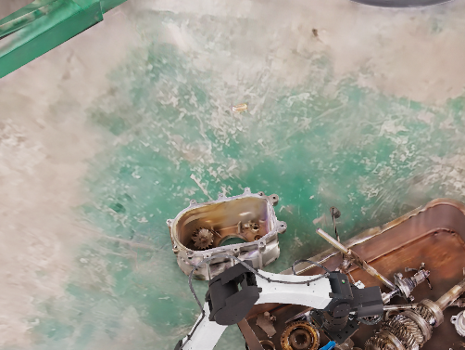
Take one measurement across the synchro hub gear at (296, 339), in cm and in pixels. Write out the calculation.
Physical span: about 9.1 cm
Endpoints: (280, 339), (319, 339)
Apparent span = 319 - 280 = 39 px
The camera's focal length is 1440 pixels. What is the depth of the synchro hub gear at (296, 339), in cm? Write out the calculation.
Depth = focal length * physical span / apparent span = 1440 * 9.1 / 39 = 336.0 cm
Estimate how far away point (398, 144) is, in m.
3.701
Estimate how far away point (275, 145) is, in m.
3.723
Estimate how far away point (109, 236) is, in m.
3.613
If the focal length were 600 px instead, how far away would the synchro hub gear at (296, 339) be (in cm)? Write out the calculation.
Depth = focal length * physical span / apparent span = 600 * 9.1 / 39 = 140.0 cm
